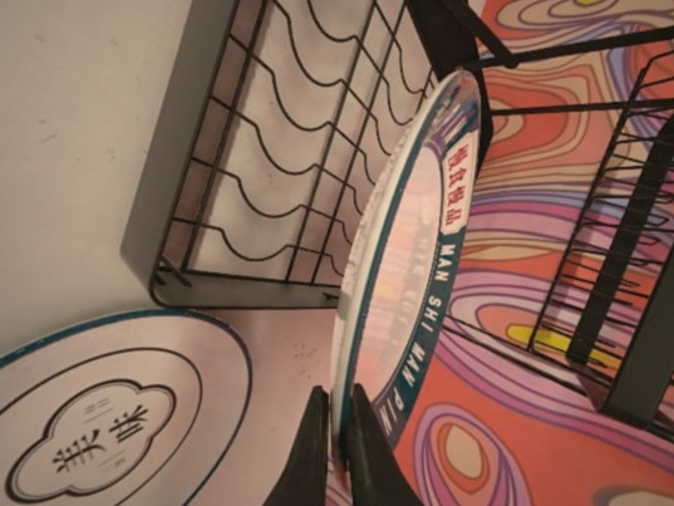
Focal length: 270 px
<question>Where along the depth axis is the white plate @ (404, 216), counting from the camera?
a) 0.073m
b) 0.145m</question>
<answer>b)</answer>
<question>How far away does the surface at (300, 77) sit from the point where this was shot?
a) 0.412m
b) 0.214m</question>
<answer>b)</answer>
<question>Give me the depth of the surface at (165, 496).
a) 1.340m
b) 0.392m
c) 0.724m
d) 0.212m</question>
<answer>d)</answer>
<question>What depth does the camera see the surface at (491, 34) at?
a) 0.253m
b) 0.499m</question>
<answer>a)</answer>
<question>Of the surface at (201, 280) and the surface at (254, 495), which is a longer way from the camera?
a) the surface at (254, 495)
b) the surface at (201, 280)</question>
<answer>a)</answer>
